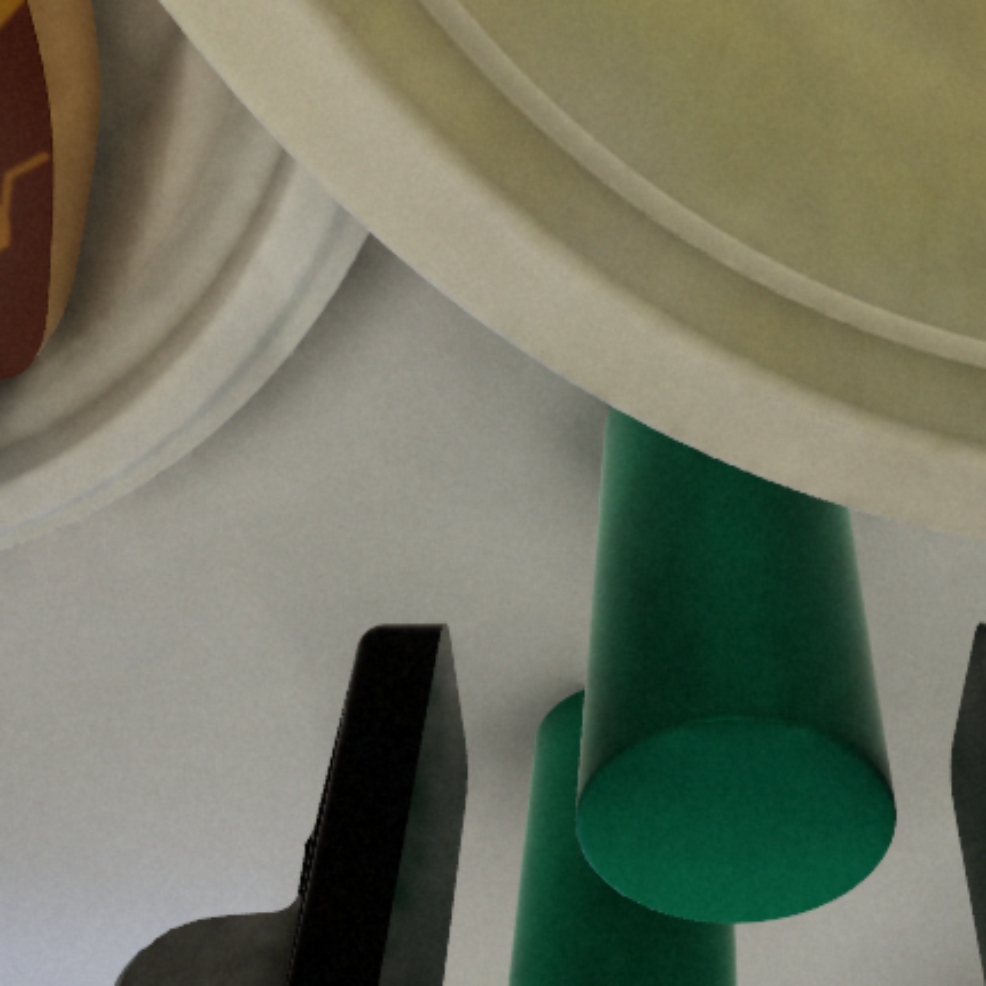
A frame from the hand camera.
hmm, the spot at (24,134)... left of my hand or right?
Left.

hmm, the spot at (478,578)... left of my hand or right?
Left.

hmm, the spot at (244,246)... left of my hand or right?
Left.

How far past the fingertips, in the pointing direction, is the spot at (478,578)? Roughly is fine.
2in.

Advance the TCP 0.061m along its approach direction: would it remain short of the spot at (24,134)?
No.

